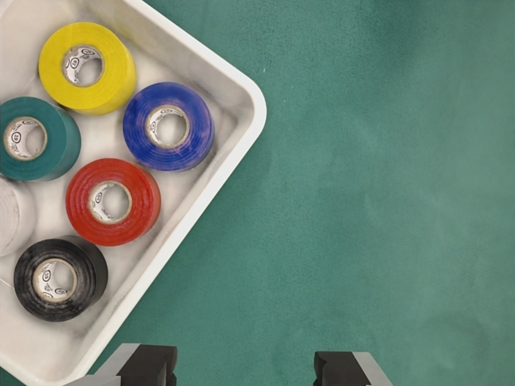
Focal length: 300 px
With the gripper as reference, the black tape near x=52, y=304 sits to the left.
The red tape near x=83, y=187 lies roughly 23 cm from the fingertips.
Counting only the direction the gripper points, the yellow tape near x=111, y=89 is ahead of the jaw tips by 17 cm.
Relative to the jaws, the side-to-side position of the green tape near x=58, y=139 is 16 cm left.
Distance from the fingertips to the blue tape near x=164, y=97: 22 cm.
The camera is separated from the green tape near x=58, y=139 by 25 cm.
From the hand camera's perspective, the green tape near x=58, y=139 is offset from the gripper centerline by 10 cm up.
